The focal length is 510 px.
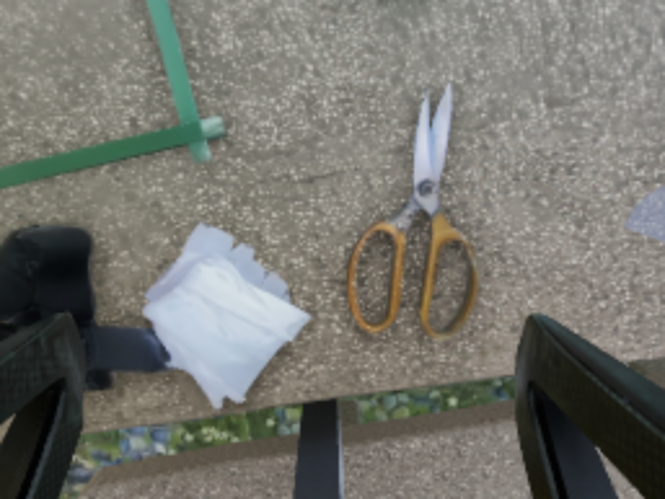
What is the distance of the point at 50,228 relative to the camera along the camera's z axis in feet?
1.31

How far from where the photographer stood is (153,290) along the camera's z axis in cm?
42.3

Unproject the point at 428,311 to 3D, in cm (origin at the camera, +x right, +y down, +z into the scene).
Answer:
(7.5, 4.8, 41.7)

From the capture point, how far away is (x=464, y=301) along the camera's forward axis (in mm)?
422

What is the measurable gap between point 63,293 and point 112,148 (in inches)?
4.75

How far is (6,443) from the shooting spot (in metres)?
0.09

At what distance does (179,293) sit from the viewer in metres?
0.41

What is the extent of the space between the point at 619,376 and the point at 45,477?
0.09m

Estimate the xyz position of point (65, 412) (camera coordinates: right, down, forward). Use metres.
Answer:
(-0.048, 0.028, 0.091)

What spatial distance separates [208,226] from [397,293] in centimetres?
16.3

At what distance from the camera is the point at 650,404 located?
6.7 centimetres

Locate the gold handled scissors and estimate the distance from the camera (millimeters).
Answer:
[438, 226], 404 millimeters

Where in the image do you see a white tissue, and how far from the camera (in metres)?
(226, 319), 0.411 metres

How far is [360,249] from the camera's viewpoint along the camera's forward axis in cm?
40.6

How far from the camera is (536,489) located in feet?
0.29
